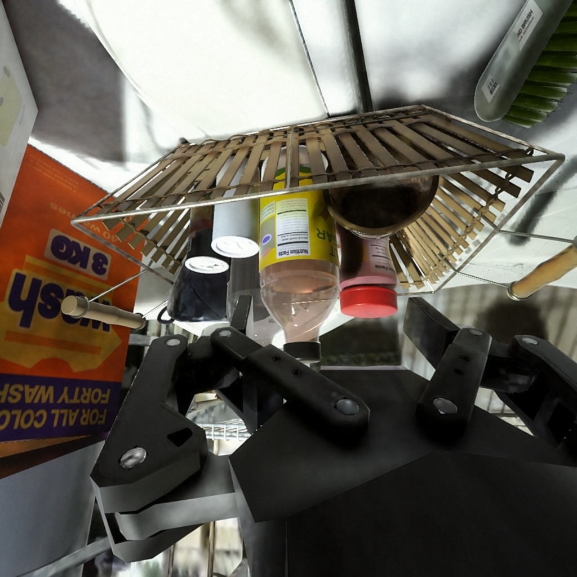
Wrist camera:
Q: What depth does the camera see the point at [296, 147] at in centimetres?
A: Its depth is about 24.1 centimeters.
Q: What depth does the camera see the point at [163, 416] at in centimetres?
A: Its depth is about 7.6 centimeters.
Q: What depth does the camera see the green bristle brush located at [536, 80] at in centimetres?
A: Its depth is about 20.7 centimeters.
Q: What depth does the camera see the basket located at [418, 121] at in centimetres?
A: Its depth is about 23.3 centimeters.
